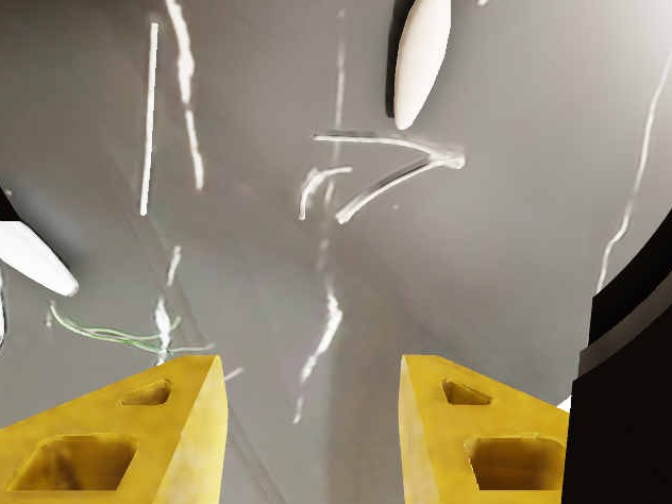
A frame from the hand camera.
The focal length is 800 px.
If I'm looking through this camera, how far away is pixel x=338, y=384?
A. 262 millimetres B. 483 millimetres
A.
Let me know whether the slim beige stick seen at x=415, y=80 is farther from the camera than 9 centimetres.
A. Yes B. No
A.
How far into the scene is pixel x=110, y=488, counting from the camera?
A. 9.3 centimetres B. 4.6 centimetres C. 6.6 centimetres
A.
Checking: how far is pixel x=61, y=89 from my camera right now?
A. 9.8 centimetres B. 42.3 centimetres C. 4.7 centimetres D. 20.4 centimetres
D.
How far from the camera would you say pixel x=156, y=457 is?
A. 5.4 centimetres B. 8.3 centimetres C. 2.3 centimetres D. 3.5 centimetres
B.
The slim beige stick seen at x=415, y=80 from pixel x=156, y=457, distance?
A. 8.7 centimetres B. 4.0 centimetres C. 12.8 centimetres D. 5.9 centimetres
C.
